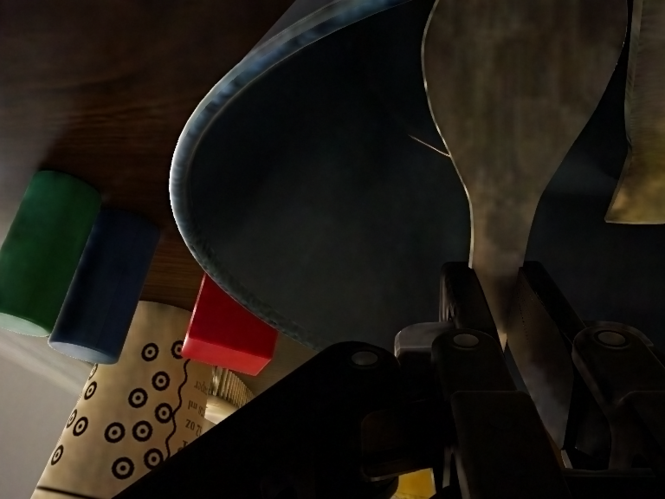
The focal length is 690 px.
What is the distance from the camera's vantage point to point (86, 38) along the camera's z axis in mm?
196

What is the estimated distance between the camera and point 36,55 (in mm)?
208

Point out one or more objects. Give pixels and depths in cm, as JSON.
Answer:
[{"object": "green block", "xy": [47, 240], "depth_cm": 26.1}]

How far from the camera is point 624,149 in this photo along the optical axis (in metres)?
0.189

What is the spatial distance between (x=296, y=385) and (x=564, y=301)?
6.2 centimetres

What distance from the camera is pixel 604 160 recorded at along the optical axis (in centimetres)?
19.5

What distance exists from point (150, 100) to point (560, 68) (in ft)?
0.427

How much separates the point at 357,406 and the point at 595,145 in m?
0.119

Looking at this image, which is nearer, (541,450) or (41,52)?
(541,450)

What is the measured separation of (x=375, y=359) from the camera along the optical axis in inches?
4.54

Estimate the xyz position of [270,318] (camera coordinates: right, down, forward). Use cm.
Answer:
(-1.6, 1.7, 17.6)

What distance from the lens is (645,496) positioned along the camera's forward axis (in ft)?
0.285

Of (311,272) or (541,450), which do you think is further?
(311,272)

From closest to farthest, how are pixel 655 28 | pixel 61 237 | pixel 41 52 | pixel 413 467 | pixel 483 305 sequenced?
pixel 655 28
pixel 413 467
pixel 483 305
pixel 41 52
pixel 61 237

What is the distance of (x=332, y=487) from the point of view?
12.0cm

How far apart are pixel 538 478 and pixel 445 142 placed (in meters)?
0.075

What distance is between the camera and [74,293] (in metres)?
0.279

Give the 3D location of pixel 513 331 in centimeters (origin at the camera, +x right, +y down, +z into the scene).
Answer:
(4.2, 1.9, 16.2)
